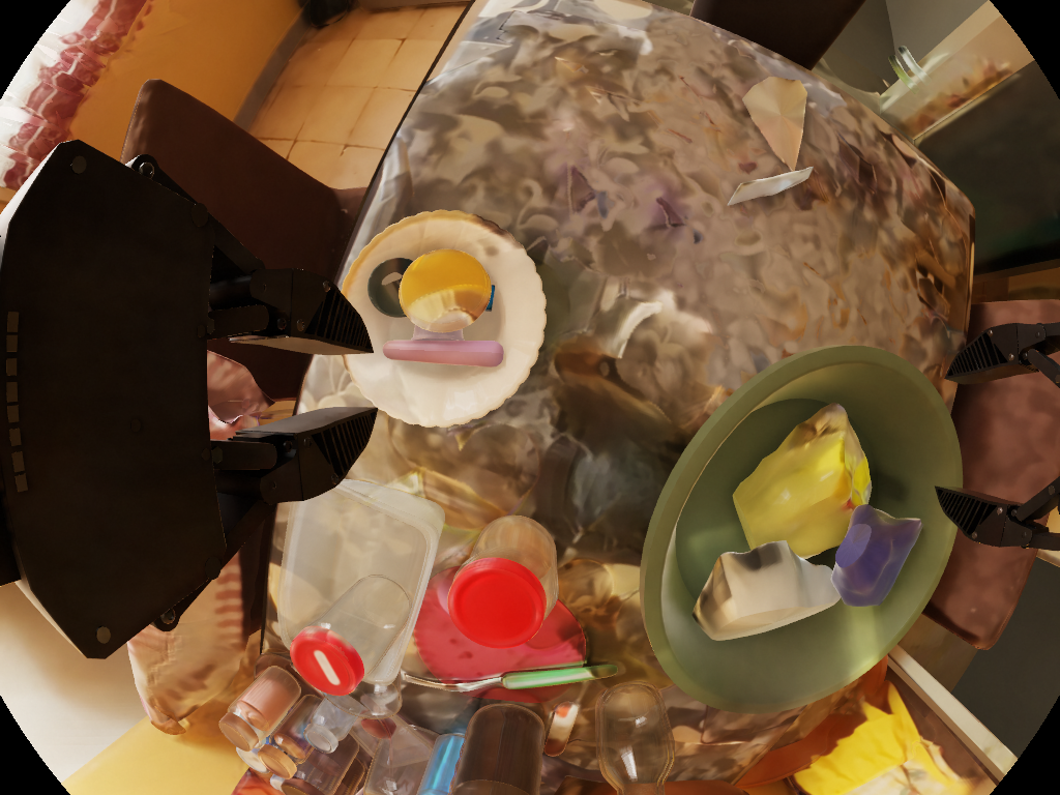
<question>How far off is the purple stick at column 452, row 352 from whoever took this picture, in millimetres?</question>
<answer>It's 286 mm away.</answer>
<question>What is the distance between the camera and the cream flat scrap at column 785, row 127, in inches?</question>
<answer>It's 11.1 in away.</answer>
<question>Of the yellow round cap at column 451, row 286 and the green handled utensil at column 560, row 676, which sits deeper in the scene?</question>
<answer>the green handled utensil</answer>
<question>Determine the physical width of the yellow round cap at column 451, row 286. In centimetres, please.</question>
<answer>That'd be about 6.5 cm.</answer>
